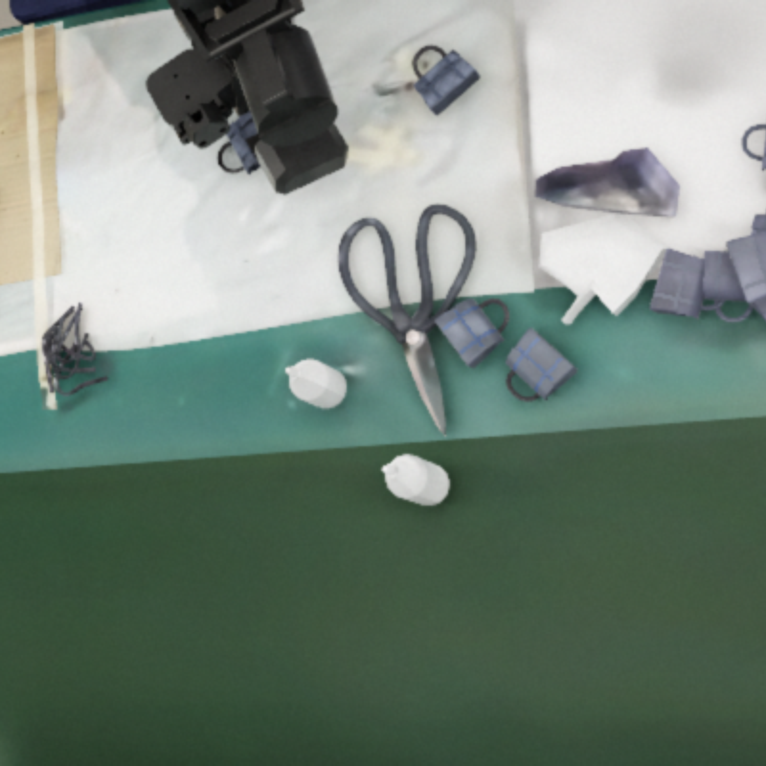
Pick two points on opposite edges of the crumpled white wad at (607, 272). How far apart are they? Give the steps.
Physical span ≈ 7.6 cm
Edges: (593, 219), (619, 314)
Apparent span = √((619 - 593)² + (314 - 219)²) = 98 px
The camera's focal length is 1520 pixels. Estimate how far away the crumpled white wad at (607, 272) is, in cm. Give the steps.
Distance = focal length × physical span / apparent span = 1520 × 7.6 / 98 = 117.9 cm
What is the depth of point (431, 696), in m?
1.117
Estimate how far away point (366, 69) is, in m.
1.225
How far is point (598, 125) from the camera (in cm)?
114.1
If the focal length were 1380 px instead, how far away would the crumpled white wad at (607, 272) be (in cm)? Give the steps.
Distance = focal length × physical span / apparent span = 1380 × 7.6 / 98 = 107.0 cm
